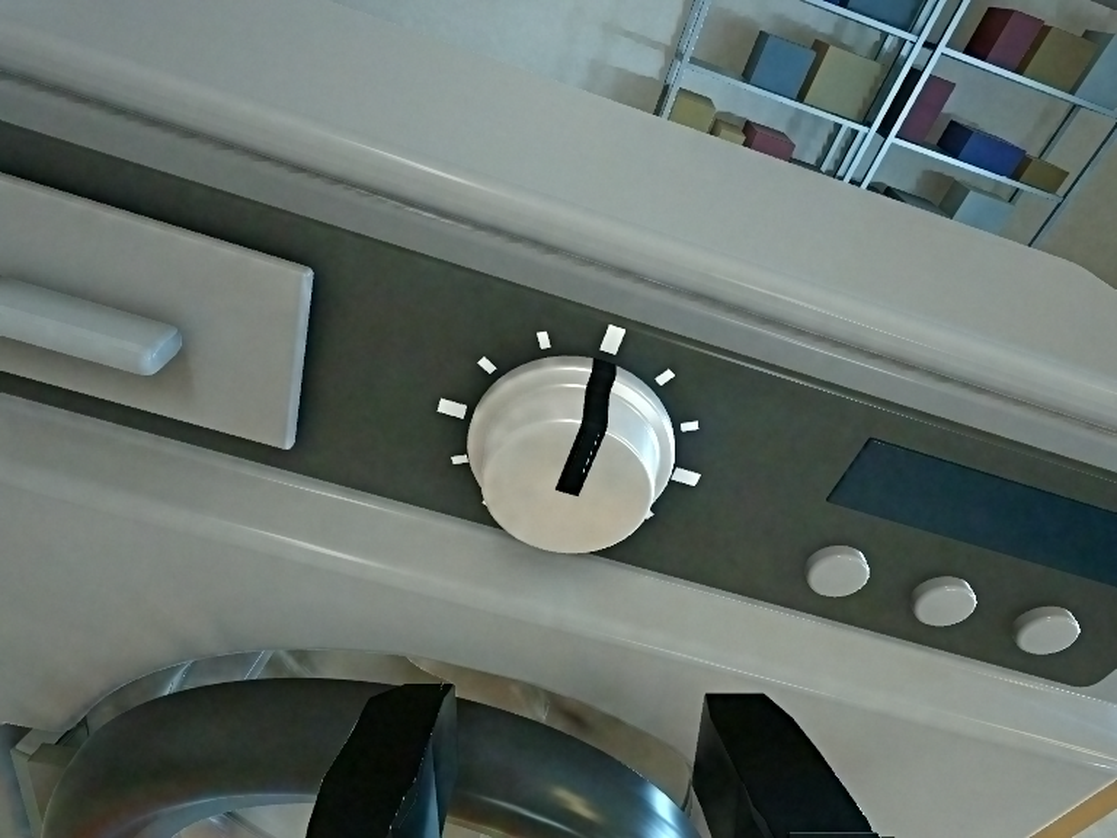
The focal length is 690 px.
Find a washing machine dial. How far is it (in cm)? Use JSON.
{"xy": [594, 424], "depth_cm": 14.5}
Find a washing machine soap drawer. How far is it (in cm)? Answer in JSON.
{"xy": [204, 365], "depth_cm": 16.1}
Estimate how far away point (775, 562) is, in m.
0.189
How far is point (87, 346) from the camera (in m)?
0.144
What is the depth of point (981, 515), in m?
0.174
